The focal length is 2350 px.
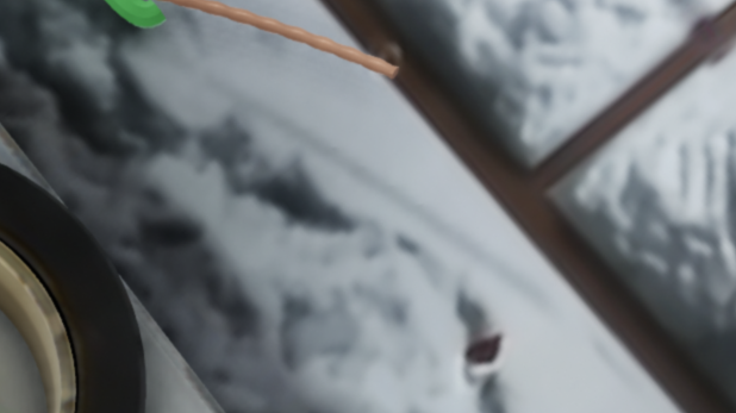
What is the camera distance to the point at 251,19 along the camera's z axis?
0.961 ft

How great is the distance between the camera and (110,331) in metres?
0.265

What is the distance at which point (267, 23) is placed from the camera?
293 millimetres

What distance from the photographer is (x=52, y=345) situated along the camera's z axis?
0.265 meters

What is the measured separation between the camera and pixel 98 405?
262mm

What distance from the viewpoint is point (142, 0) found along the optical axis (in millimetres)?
299
